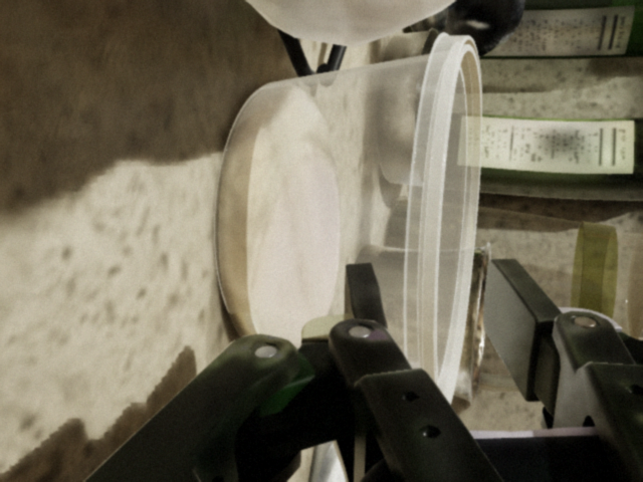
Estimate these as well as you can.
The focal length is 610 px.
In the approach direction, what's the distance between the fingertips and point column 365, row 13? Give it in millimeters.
Close to 25 millimeters.
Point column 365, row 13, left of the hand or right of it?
Confirmed: left.
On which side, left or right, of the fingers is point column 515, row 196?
Point column 515, row 196? right.
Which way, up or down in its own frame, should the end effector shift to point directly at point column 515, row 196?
Shift down.
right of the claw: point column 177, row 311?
no
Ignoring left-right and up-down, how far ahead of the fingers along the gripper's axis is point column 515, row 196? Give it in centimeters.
36 centimeters or so.
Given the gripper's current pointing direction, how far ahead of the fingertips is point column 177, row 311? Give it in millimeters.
Point column 177, row 311: 18 millimeters.
